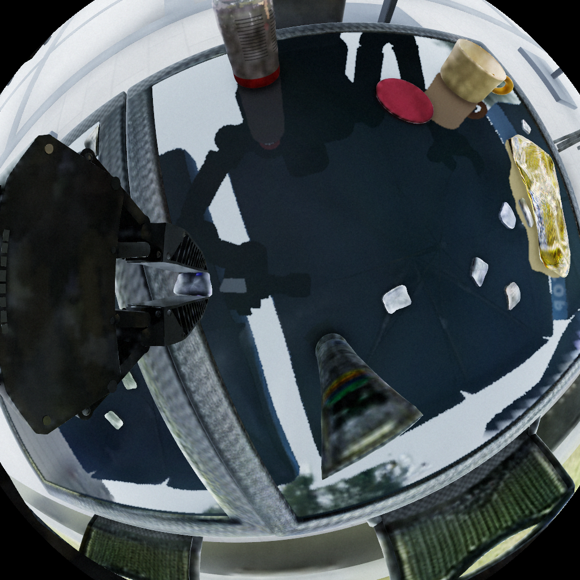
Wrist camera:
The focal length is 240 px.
What's the depth to the yellow snack wrapper at (540, 183)? Reply in plain English. The estimated depth of the yellow snack wrapper at (540, 183) from the camera is 0.203 metres.
Distance of point (242, 333) from the lens? Reply in plain English. From the lens, point (242, 333) is about 0.243 metres away.
Find the distance between the tall striped container at (374, 419) and the camera. Reply in plain English. The distance from the camera to the tall striped container at (374, 419) comes out to 0.096 metres.
Find the distance between point (216, 388) and the camera. Reply in plain English. Point (216, 388) has a depth from the camera of 0.240 metres.
quick check: the red round coaster at (395, 97) or the clear bottle at (244, 22) closer to cam? Reply in plain English. Between the red round coaster at (395, 97) and the clear bottle at (244, 22), the one that comes first in depth is the clear bottle.
How long would a straight line from the tall striped container at (374, 419) to the clear bottle at (244, 22) be? Reply in plain English. Straight-line distance, the tall striped container at (374, 419) to the clear bottle at (244, 22): 0.329 metres.
Looking at this photo, what's the depth of the cream mug at (464, 81)? Reply in plain English. The range from the camera to the cream mug at (464, 81) is 0.192 metres.
